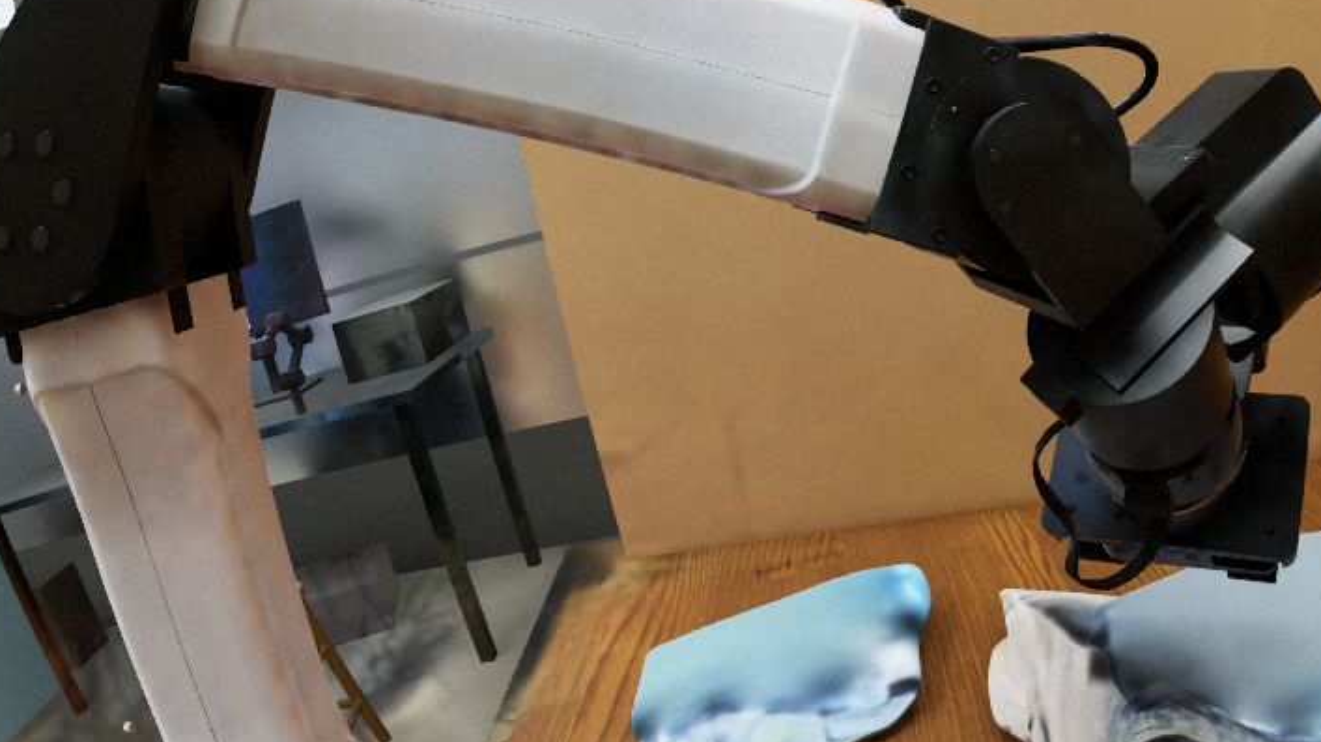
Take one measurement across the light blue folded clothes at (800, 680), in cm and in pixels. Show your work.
Real span ≈ 20.3 cm
Opposite edges: (637, 741), (922, 635)
Apparent span = √((922 − 637)² + (741 − 635)²) = 304 px
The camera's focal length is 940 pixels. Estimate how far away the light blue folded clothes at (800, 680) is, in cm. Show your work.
Distance = focal length × real span ÷ apparent span = 940 × 20.3 ÷ 304 = 62.8 cm
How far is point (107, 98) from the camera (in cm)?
16.8
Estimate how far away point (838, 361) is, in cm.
80.4
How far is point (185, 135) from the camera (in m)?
0.210
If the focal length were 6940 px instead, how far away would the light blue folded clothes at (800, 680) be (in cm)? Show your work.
Distance = focal length × real span ÷ apparent span = 6940 × 20.3 ÷ 304 = 463.4 cm
